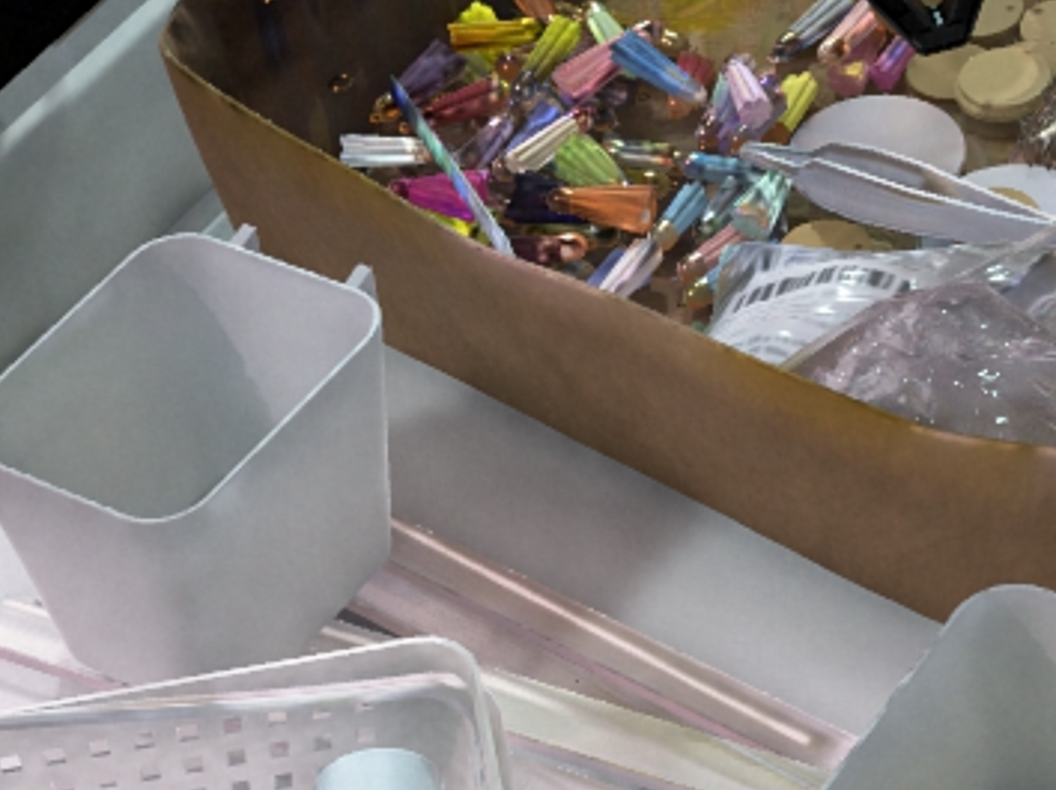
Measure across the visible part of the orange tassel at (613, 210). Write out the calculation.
Real size ≈ 3.0 cm
Endpoints: (552, 210), (655, 210)
Size in the image = 655 - 552 = 103 px
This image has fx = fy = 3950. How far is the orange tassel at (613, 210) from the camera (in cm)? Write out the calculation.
Distance = focal length · real size / size in the image = 3950 · 3.0 / 103 = 115.0 cm
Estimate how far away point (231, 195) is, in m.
1.116
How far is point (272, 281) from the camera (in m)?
1.020
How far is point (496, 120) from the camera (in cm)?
114.7
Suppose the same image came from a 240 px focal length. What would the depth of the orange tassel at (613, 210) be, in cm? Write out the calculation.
Distance = focal length · real size / size in the image = 240 · 3.0 / 103 = 7.0 cm
